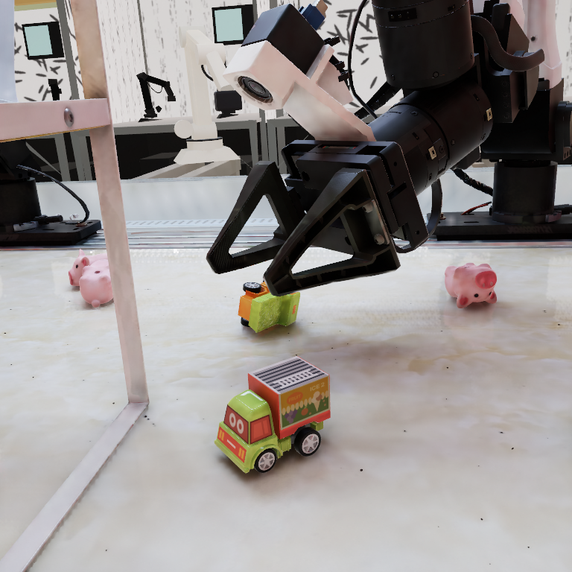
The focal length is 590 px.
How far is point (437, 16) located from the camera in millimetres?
341

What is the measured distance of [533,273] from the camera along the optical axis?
51.0 centimetres

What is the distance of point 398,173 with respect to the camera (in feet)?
1.08

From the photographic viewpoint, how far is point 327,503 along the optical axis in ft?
0.80

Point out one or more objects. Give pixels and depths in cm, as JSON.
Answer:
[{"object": "small pink pig toy", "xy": [465, 282], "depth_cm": 43.3}, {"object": "toy truck", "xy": [268, 421], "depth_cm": 26.2}]

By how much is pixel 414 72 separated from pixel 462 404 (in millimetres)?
200

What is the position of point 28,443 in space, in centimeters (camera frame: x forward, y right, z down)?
(29.8, -12.9, 7.9)

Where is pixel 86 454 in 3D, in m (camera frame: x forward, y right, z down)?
(0.286, -0.096, 0.081)

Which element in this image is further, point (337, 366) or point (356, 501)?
point (337, 366)

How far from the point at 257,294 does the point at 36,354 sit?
0.16 metres

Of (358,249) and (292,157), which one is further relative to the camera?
(292,157)

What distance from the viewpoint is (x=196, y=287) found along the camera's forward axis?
528mm

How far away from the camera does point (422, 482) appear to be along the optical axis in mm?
252

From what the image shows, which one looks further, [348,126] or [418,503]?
[348,126]

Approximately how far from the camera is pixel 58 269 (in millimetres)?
612

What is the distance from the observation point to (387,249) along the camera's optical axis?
0.33m

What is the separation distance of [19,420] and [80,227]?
449mm

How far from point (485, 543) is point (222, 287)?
0.35 meters
